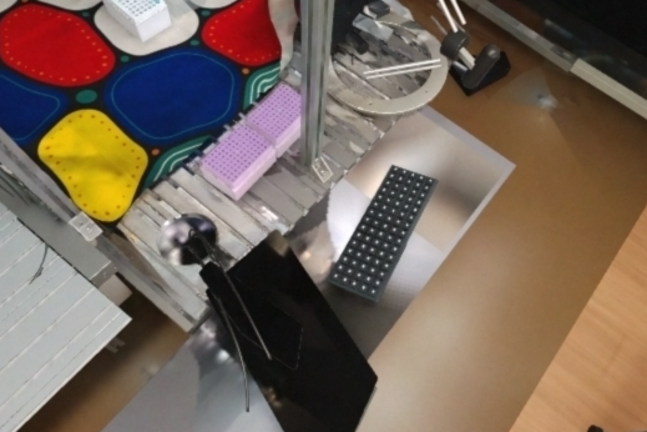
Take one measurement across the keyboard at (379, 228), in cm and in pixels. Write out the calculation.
Actual span ≈ 10.3 cm
Edges: (360, 219), (407, 243)
Span in the image = √((407 − 360)² + (243 − 219)²) = 53 px
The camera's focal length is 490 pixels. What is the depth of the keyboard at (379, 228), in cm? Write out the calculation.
Distance = focal length × actual span ÷ span in the image = 490 × 10.3 ÷ 53 = 95.2 cm
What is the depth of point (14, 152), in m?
0.665
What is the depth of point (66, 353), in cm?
71.4
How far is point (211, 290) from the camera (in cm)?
81.3
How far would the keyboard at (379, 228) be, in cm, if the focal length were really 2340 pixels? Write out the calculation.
Distance = focal length × actual span ÷ span in the image = 2340 × 10.3 ÷ 53 = 454.8 cm
